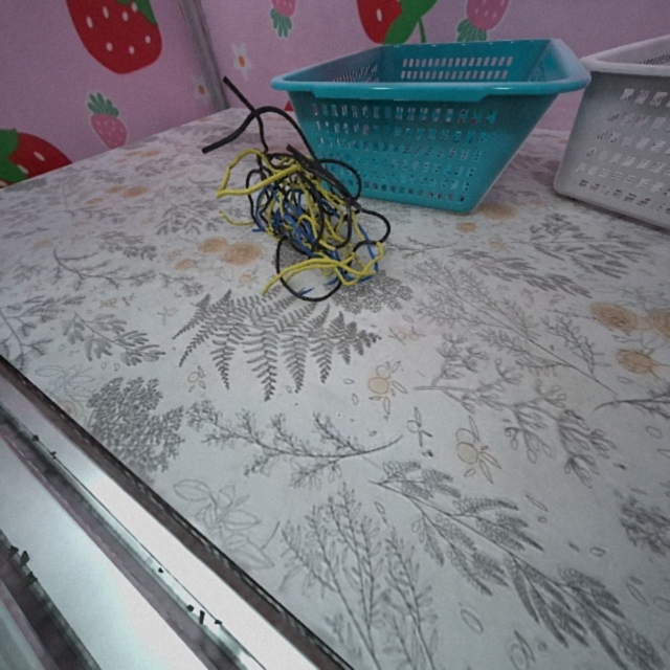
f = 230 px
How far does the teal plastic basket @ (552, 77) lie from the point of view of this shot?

0.208 m

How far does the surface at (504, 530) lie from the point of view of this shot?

0.104 m

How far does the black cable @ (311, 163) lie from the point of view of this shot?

0.147 m

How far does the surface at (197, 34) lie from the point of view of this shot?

0.565 m

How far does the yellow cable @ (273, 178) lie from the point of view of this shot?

0.134 m

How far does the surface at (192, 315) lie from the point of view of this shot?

0.192 m

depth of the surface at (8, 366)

0.191 m

